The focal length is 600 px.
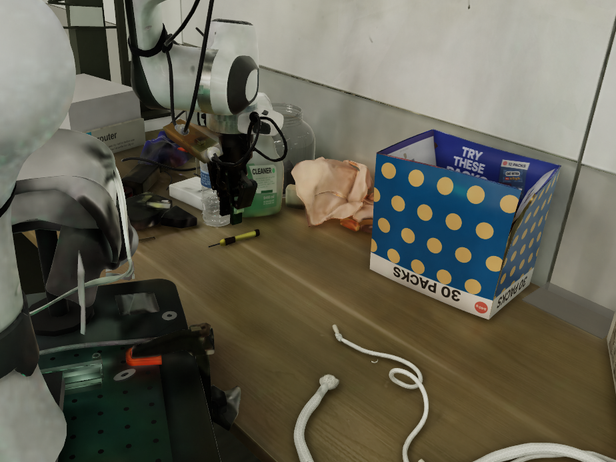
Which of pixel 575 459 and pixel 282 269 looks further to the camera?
pixel 282 269

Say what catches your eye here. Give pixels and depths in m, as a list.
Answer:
- crumpled peach cloth (317, 189): 1.262 m
- open cardboard box (450, 221): 0.946 m
- thin white cord (403, 361): 0.854 m

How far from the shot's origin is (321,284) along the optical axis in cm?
104.7

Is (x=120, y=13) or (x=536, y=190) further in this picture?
(x=120, y=13)

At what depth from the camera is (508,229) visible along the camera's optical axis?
2.945 feet

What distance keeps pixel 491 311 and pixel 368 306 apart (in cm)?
19.8

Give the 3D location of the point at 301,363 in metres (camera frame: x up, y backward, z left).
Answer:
(-0.190, -0.856, 0.010)

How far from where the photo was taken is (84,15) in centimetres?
167.3

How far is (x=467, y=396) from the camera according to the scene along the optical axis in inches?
31.95

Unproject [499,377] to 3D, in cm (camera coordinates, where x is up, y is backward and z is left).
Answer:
(-20.8, -84.8, -27.2)

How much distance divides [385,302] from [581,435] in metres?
0.356

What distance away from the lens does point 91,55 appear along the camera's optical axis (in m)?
1.733

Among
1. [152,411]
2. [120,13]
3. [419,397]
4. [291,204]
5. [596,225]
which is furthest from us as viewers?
[120,13]

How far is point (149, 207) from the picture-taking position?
123.9 cm

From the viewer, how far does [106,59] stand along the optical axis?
1.766 metres

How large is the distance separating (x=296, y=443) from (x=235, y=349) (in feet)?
0.675

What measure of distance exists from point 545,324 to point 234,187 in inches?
22.57

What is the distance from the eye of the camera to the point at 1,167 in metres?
0.356
